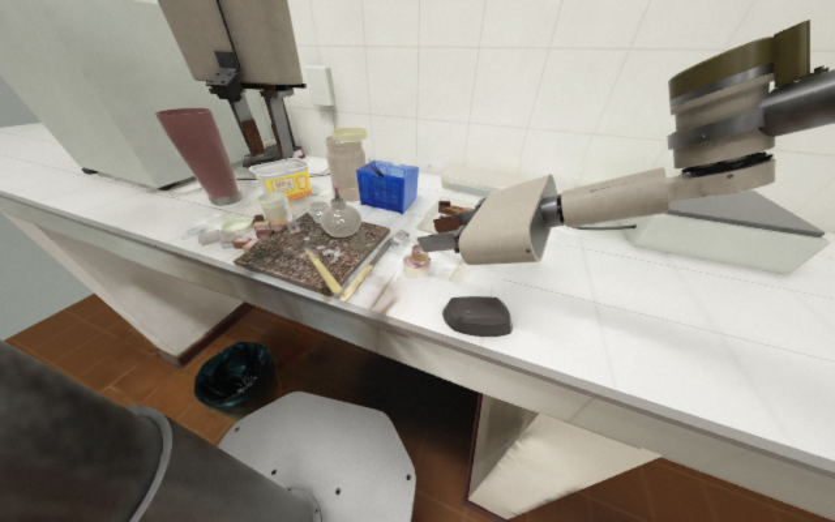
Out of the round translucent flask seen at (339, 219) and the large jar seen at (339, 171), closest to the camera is the round translucent flask.
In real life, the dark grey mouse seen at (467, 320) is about 94 millimeters long.
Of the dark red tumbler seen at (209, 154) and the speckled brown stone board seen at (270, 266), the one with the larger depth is the dark red tumbler.
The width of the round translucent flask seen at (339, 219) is 74 millimeters.
